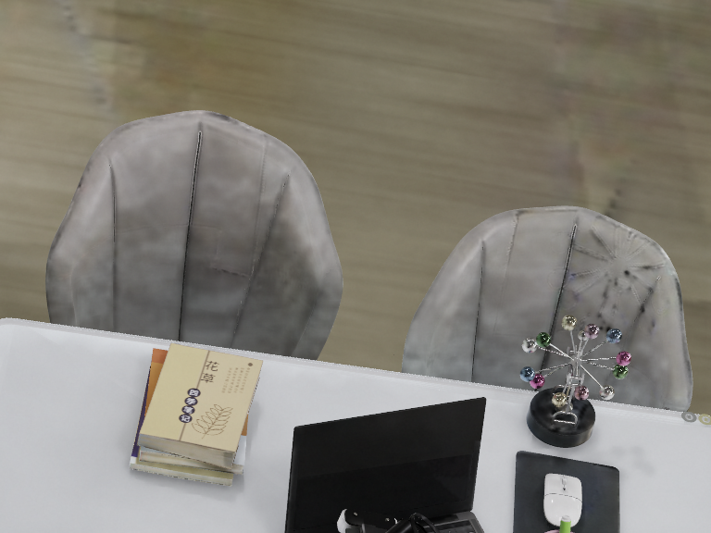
The z-distance from the camera to the thick yellow book @ (207, 393) is 13 feet.
The z-distance from the camera to the white computer mouse @ (566, 501) is 13 feet.
The z-distance from the camera to the surface at (556, 256) is 14 feet.
The z-distance from the camera to the surface at (240, 186) is 14 feet.
The z-distance from the camera to the surface at (305, 447) is 12 feet.
The z-distance from the camera to the surface at (235, 390) is 13 feet.
The camera is separated from the surface at (440, 415) by 12 feet.
